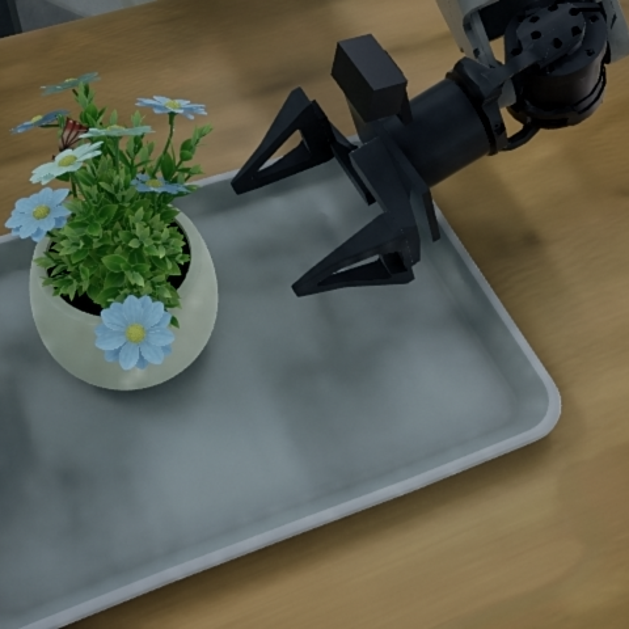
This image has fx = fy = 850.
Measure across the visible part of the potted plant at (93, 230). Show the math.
True size: about 11.2 cm
Endpoints: (11, 232), (196, 229)
Size in pixels = sqrt((196 - 11)^2 + (232 - 229)^2) = 185 px
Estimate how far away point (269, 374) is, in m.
0.565
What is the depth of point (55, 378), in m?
0.558
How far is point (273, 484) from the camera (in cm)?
52.5
